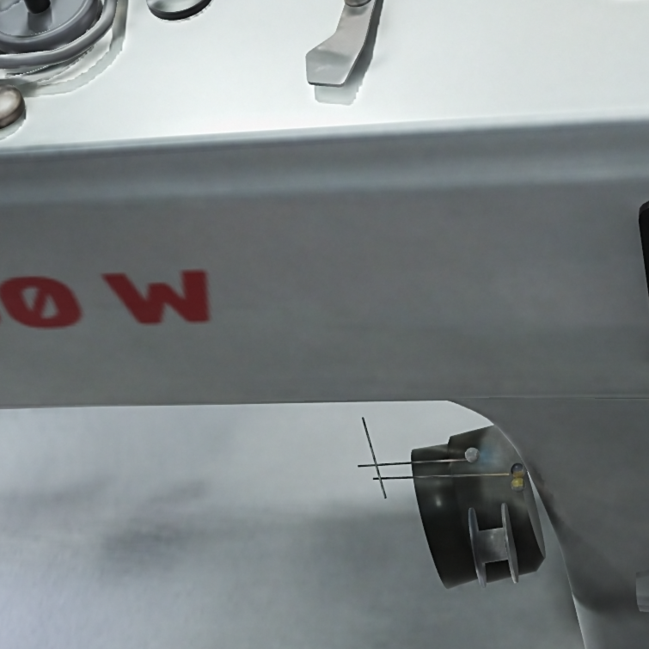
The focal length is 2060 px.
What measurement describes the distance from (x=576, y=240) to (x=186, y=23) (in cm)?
10.2

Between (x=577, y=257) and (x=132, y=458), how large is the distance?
0.868 feet

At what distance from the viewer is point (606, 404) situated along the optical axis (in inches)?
19.27

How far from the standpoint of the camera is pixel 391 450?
65.7 cm

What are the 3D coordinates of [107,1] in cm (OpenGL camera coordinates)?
(-4.9, 7.3, -46.7)

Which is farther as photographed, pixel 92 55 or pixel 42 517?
pixel 42 517

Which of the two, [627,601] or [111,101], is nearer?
[111,101]

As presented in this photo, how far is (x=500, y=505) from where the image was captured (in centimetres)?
51.5

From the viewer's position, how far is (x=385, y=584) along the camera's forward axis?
624 millimetres

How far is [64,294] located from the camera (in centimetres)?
48.5

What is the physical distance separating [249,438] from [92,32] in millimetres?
237

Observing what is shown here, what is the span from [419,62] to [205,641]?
0.24 metres

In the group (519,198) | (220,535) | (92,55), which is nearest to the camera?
(519,198)

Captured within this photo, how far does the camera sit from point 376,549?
633 mm

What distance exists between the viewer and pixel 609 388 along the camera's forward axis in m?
0.48

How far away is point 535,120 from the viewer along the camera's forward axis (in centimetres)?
42.5

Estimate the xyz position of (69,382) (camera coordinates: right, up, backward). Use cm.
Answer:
(-6.3, -1.4, -51.1)
